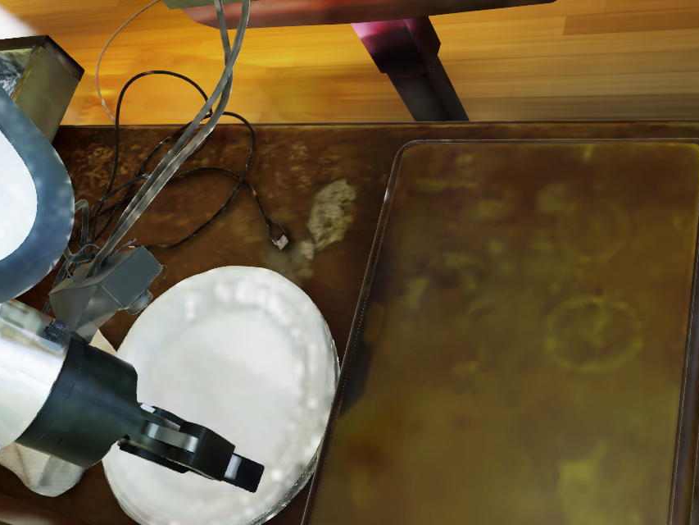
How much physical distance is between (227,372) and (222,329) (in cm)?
4.7

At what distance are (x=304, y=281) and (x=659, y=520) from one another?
1.335ft

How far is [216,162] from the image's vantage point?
2.830 ft

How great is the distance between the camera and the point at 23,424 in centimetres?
44.4

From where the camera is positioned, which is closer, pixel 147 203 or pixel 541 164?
pixel 147 203

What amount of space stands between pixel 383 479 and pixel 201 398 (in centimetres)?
26.1

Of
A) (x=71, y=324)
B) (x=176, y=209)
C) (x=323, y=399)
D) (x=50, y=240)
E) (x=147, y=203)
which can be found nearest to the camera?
(x=50, y=240)

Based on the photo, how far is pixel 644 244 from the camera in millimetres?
502

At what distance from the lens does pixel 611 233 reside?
20.24 inches

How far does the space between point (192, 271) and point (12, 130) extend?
467 mm

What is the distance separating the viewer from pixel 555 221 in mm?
534

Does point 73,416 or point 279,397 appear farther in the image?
point 279,397

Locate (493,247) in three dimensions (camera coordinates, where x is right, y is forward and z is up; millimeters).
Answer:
(105, 545, 11)

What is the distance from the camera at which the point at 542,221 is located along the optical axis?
1.765 ft

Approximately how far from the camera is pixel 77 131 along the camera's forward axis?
3.247 feet

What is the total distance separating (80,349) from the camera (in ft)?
1.571

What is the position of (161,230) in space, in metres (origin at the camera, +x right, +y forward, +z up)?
(-0.216, 0.855, 0.036)
